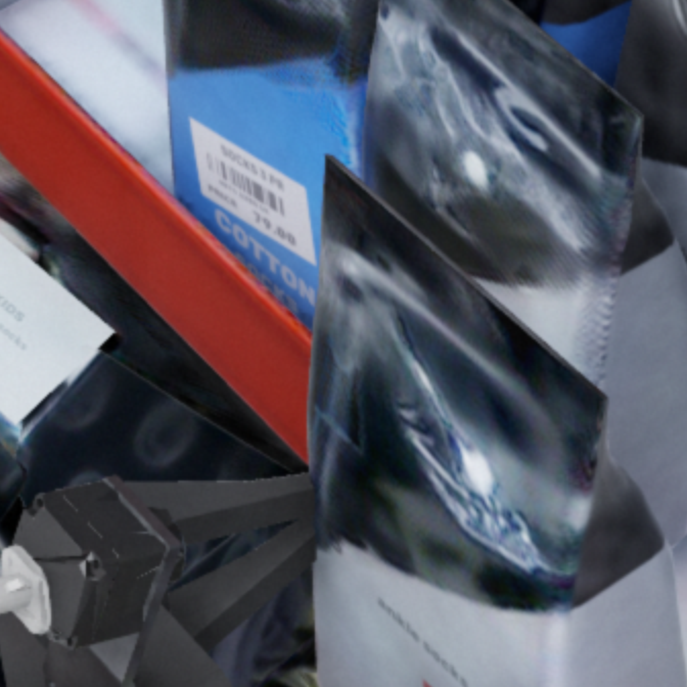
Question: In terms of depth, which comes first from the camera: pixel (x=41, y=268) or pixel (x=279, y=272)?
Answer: pixel (x=279, y=272)

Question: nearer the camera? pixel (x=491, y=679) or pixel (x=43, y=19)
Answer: pixel (x=491, y=679)

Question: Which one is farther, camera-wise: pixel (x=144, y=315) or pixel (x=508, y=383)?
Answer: pixel (x=144, y=315)

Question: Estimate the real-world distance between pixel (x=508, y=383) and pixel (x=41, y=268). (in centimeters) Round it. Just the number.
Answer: 68

